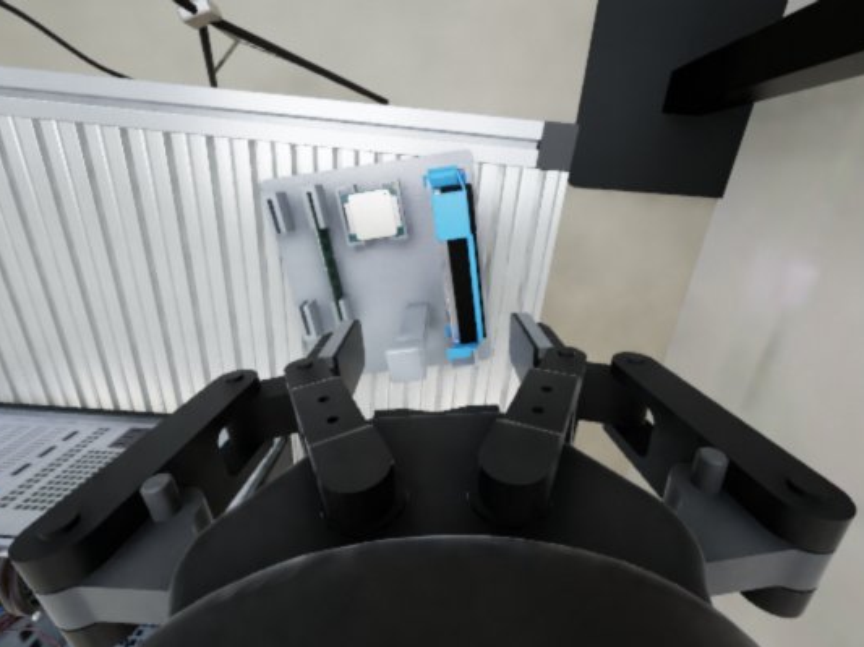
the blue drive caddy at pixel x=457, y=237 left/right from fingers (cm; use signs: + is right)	1.4
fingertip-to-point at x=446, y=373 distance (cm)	28.5
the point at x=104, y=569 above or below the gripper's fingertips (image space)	below
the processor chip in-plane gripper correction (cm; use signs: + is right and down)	[-5.7, -2.8]
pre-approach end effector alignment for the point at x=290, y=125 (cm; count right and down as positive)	[-13.4, -10.9]
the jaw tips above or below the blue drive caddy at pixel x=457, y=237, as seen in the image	below
